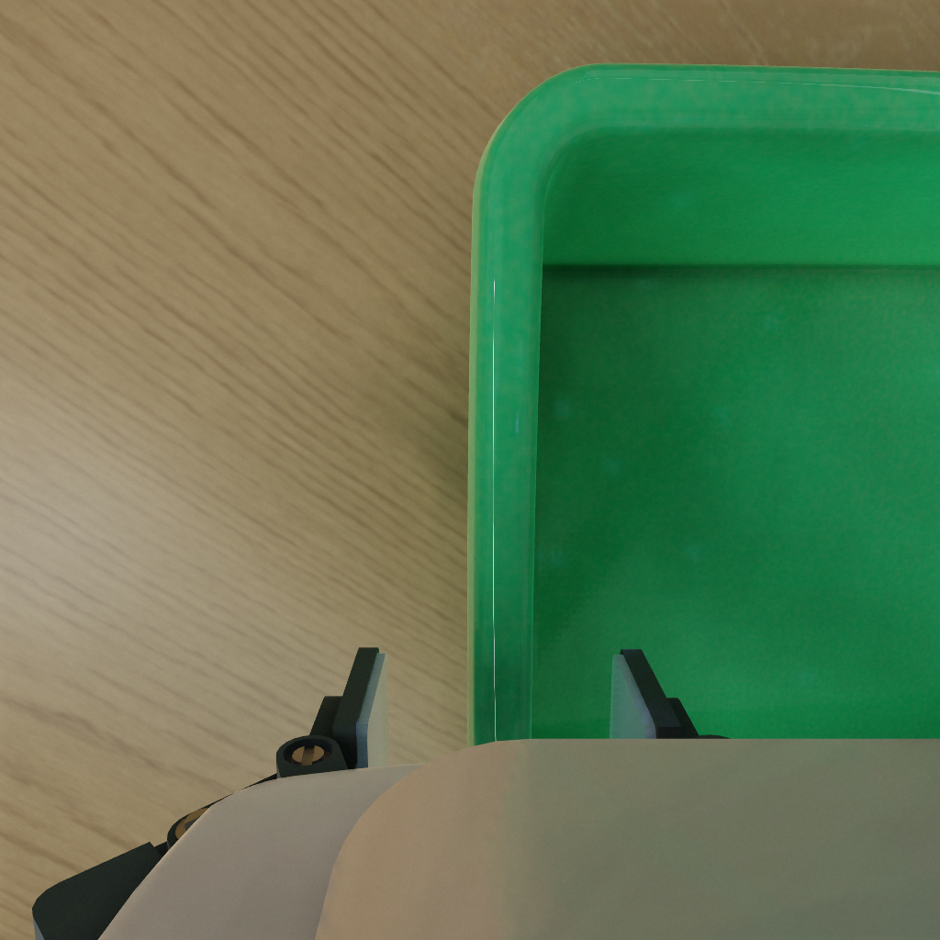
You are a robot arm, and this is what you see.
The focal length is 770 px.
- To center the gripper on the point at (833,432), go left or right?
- Right
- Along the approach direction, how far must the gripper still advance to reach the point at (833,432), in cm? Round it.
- Roughly 12 centimeters
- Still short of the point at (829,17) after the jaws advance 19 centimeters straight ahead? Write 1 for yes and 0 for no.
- 0
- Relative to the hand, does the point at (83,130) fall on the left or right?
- Left
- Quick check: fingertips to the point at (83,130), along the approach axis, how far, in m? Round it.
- Roughly 0.08 meters
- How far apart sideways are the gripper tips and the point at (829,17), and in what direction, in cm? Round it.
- Right: 12 centimeters
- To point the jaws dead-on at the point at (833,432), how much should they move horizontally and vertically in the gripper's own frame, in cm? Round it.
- Right: 14 centimeters, then up: 5 centimeters
